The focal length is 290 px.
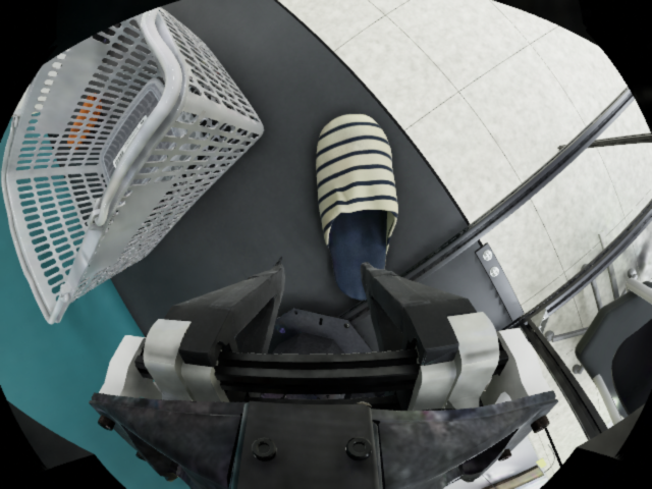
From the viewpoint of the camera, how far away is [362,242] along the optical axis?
1.282 feet

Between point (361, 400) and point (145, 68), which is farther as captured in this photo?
point (145, 68)

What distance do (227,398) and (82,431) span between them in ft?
1.952

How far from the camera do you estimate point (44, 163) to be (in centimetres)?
34.8

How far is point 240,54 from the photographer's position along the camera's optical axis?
1.248 ft

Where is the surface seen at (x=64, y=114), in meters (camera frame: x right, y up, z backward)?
(-0.456, 0.227, -0.311)

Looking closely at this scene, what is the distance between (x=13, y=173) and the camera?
0.956ft

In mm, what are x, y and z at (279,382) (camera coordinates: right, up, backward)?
(-14, -42, -80)

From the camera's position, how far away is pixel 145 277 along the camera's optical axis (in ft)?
1.765

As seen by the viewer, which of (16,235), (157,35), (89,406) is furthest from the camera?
(89,406)

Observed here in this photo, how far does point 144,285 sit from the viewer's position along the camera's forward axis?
1.788 feet

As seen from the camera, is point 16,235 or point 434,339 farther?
point 16,235

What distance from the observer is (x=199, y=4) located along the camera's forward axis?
37.2 centimetres

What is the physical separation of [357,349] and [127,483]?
0.556m

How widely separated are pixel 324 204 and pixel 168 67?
9.99 inches

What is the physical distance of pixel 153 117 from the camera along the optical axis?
0.153 meters

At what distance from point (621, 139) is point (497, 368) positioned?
3.084 feet
